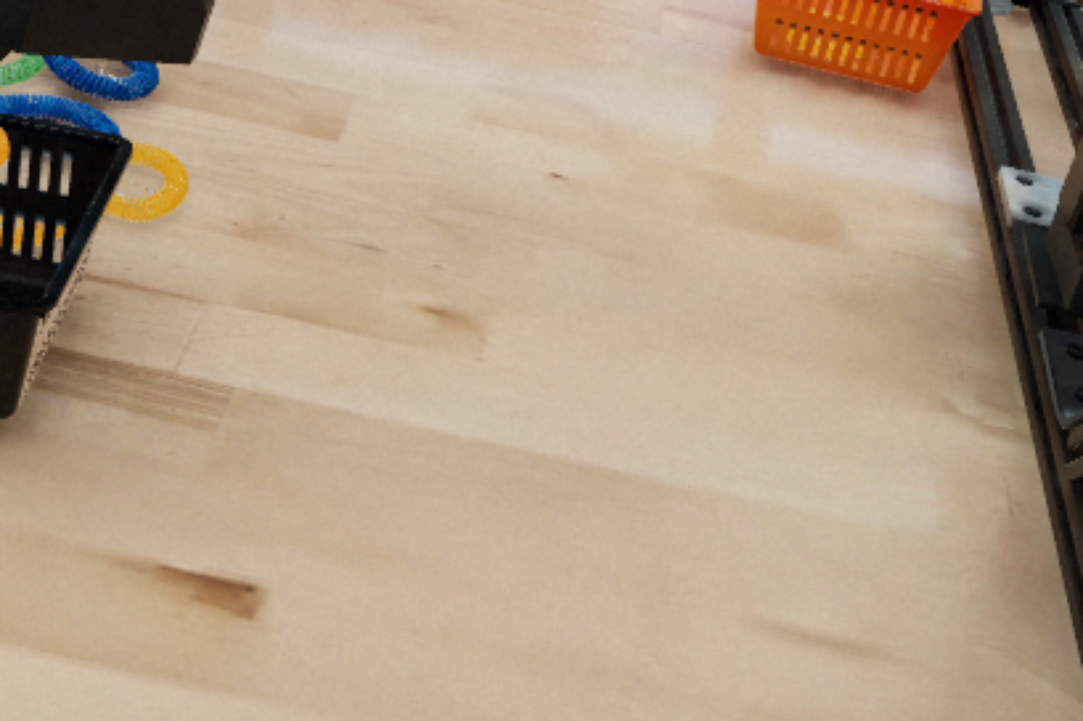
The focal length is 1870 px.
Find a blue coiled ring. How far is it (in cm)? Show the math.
Location: (139, 78)
Endpoints: (55, 76), (158, 83)
Span in the image = sqrt((158 - 55)^2 + (83 - 76)^2) = 103 px
Actual span: about 4.2 cm
Depth = focal length * actual span / span in the image = 1870 * 4.2 / 103 = 76.3 cm
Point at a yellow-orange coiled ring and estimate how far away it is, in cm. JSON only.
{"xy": [165, 202], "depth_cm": 69.3}
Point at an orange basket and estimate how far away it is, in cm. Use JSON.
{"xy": [891, 27], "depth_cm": 90.5}
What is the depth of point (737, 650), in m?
0.55
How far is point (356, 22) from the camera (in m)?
0.88
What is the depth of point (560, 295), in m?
0.71
